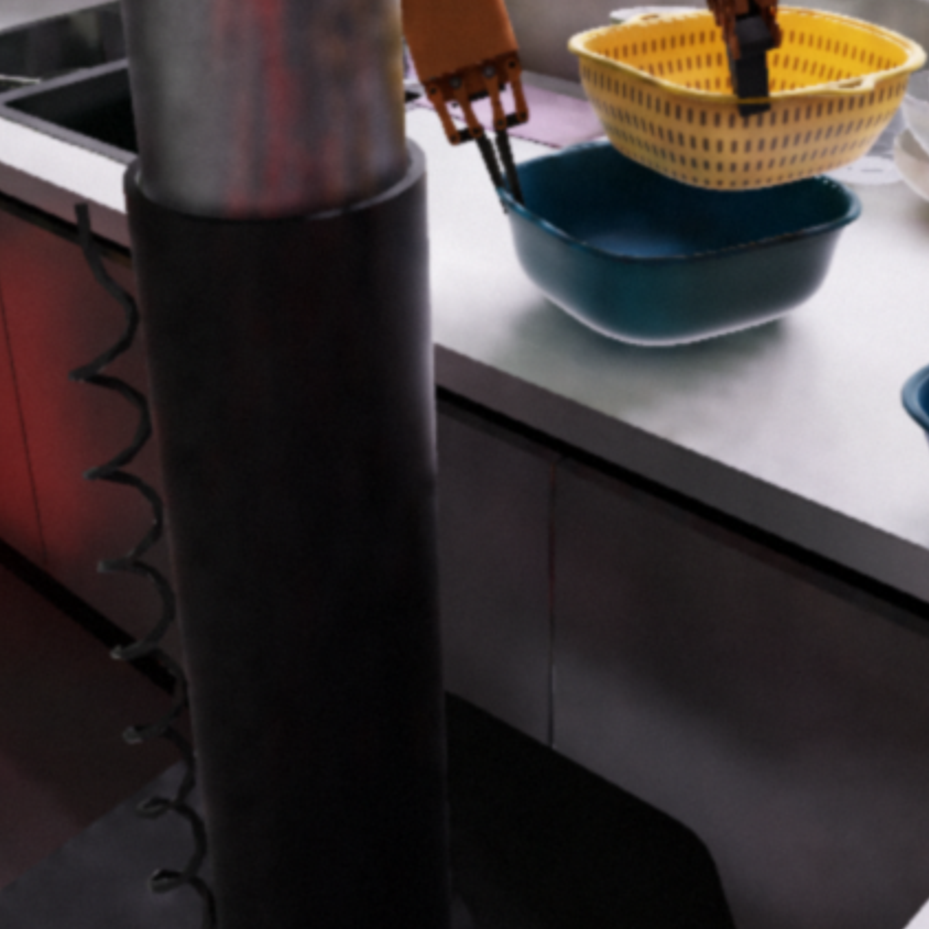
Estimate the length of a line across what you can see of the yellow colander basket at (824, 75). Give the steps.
Real span ≈ 22.8 cm
Edges: (590, 103), (904, 93)
Span in pixels = √((904 − 590)² + (103 − 93)²) = 314 px
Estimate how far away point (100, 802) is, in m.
1.682
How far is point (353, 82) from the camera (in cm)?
67.9
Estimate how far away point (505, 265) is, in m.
1.295
